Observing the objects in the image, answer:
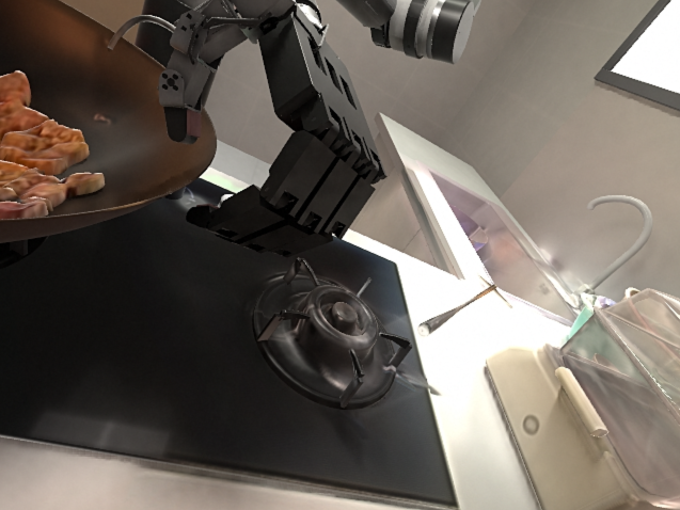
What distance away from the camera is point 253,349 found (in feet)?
1.440

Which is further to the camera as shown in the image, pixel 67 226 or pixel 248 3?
pixel 248 3

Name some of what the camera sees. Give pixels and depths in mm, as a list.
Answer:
- clear steamer tier (597,377): 468 mm

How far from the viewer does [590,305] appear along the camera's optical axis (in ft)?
2.715

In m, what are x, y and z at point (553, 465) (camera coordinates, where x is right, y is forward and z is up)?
(0.271, 0.469, -0.267)

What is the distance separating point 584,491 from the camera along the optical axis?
0.427m

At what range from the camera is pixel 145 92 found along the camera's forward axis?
1.530ft

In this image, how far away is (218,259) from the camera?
52.1 cm

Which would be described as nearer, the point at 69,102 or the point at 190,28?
the point at 190,28

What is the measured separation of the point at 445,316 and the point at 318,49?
1.577ft

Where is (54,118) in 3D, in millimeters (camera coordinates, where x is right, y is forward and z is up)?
(-315, 441, 151)

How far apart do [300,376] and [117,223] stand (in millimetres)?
291

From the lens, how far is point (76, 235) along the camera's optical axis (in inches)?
17.33

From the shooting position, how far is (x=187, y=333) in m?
0.414

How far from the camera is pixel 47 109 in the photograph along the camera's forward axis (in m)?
0.443

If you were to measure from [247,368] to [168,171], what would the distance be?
218 millimetres

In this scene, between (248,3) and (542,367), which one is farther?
(542,367)

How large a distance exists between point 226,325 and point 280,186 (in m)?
0.230
